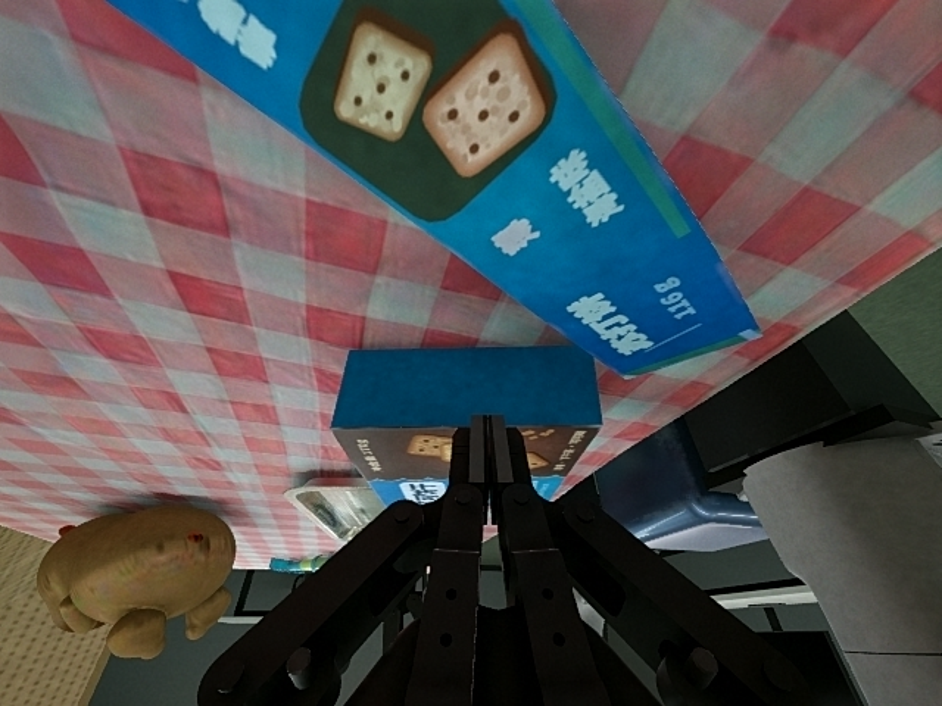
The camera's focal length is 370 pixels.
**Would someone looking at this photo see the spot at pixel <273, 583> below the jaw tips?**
yes

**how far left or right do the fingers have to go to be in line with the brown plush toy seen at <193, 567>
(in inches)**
left by 12.0 inches

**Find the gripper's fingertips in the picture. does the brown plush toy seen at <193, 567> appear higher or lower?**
lower

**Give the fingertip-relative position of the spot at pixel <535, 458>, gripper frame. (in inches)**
right by 1.2 inches; down by 2.1 inches; forward by 1.7 inches

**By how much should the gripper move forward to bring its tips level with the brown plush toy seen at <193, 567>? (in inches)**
approx. 4.6 inches

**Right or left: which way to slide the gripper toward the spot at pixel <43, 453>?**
left

